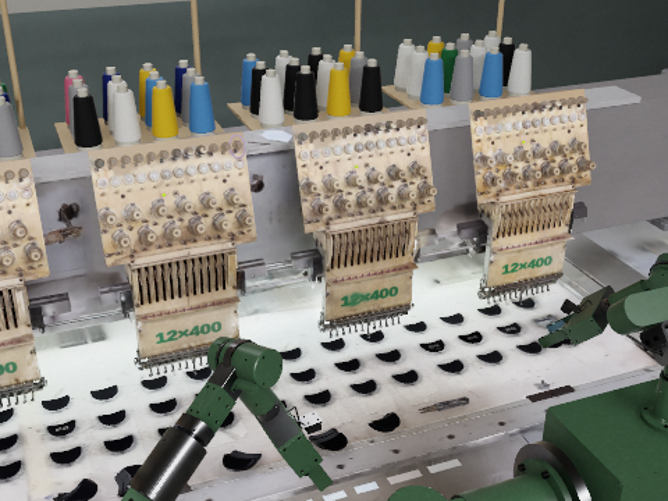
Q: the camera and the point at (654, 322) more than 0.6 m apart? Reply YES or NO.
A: YES
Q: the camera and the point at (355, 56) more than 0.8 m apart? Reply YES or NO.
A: YES
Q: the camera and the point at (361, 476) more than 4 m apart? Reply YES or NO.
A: NO
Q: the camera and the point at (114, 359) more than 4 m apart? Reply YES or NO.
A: NO
